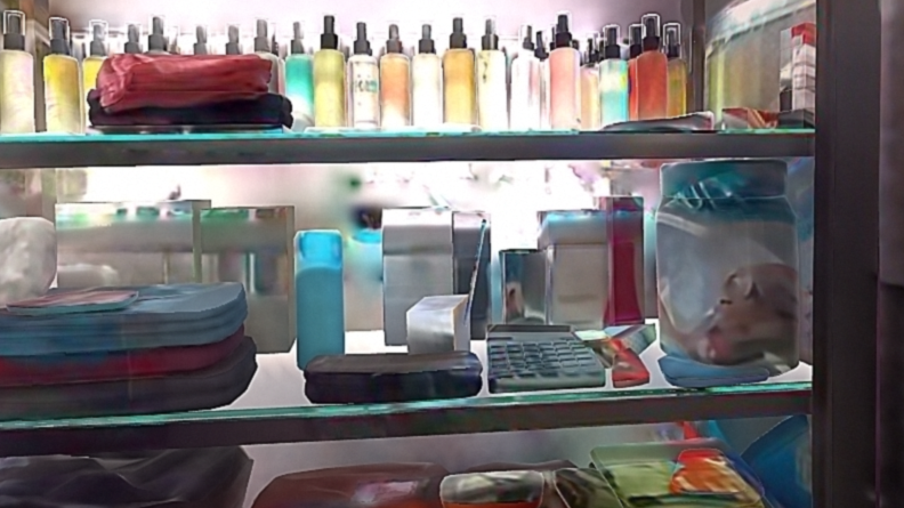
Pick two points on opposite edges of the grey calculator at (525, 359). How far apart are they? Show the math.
Physical size ≈ 11.7 cm
Endpoints: (486, 359), (597, 359)
Apparent size = 597 - 486 = 111 px
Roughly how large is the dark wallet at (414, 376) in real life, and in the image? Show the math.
Physical size ≈ 17.0 cm
Endpoints: (305, 380), (480, 375)
Apparent size = sqrt((480 - 305)^2 + (380 - 375)^2) = 175 px
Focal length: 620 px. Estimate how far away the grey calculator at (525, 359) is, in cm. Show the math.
Depth = focal length * physical size / apparent size = 620 * 11.7 / 111 = 65.4 cm
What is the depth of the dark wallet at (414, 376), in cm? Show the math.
Depth = focal length * physical size / apparent size = 620 * 17.0 / 175 = 60.2 cm
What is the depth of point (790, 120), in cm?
65.6
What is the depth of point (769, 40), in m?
0.75
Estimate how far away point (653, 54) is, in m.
0.80
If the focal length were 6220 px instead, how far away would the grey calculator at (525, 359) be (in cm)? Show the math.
Depth = focal length * physical size / apparent size = 6220 * 11.7 / 111 = 655.6 cm
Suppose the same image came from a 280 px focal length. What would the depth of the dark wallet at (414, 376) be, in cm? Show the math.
Depth = focal length * physical size / apparent size = 280 * 17.0 / 175 = 27.2 cm
